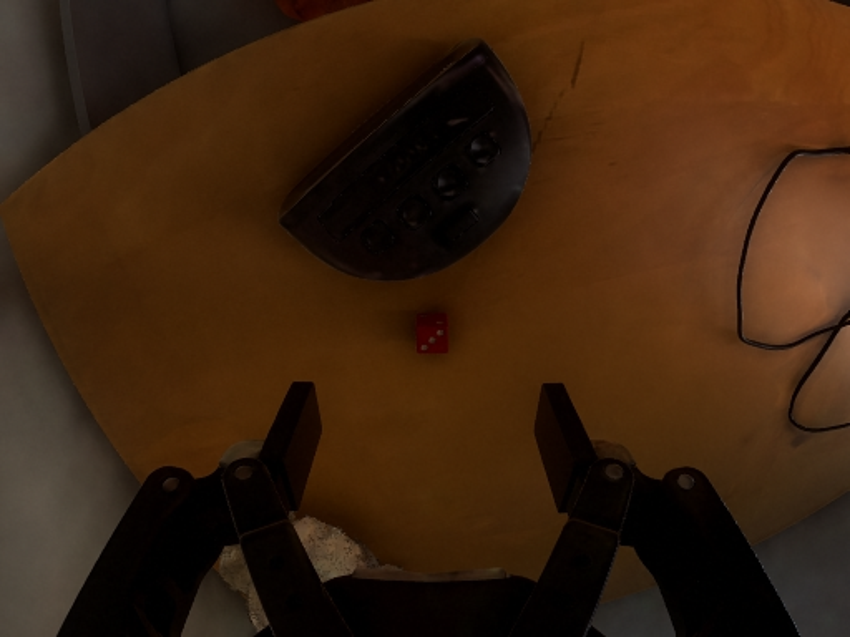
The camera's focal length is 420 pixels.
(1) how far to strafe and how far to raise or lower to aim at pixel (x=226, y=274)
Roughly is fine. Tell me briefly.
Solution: 10 centimeters left and 2 centimeters up should do it.
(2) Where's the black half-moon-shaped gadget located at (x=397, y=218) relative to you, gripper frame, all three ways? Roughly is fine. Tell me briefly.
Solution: The fingertips need to go 1 centimeter left, 6 centimeters up and 2 centimeters forward.
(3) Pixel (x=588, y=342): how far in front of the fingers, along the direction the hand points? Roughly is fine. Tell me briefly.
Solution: About 6 centimeters.
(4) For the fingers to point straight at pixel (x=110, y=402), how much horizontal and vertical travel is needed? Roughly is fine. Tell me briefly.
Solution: 21 centimeters left and 6 centimeters down, then it's aligned.
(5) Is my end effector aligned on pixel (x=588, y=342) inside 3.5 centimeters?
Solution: No
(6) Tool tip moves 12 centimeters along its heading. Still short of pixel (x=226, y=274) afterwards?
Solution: No
